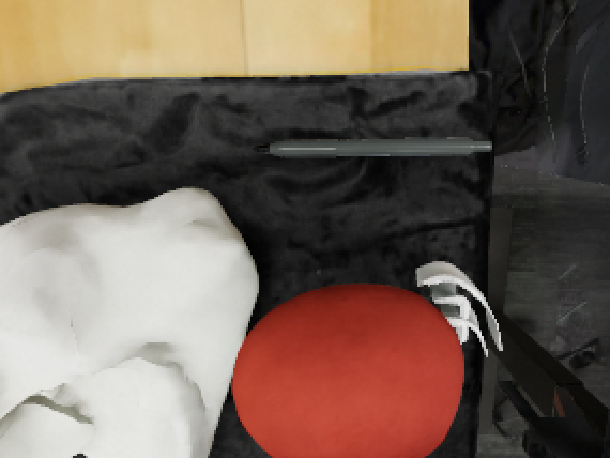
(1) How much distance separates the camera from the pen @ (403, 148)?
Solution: The depth is 224 mm.
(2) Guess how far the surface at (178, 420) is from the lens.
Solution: 241 mm from the camera.
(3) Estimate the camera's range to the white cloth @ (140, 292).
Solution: 216 mm or so.
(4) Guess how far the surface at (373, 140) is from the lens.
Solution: Looks like 229 mm.
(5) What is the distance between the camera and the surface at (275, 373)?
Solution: Around 120 mm.
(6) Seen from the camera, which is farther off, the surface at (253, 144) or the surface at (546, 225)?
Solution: That would be the surface at (546, 225).
